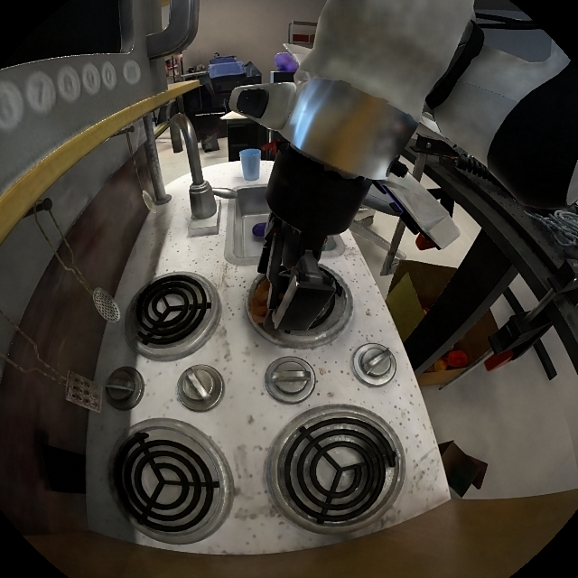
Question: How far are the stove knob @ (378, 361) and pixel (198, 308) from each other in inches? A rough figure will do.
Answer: 9

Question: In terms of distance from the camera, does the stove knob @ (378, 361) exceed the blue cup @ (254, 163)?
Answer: no

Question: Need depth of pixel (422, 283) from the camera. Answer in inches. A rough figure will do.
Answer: 33

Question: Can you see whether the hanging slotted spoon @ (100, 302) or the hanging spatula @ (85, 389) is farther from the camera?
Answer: hanging slotted spoon

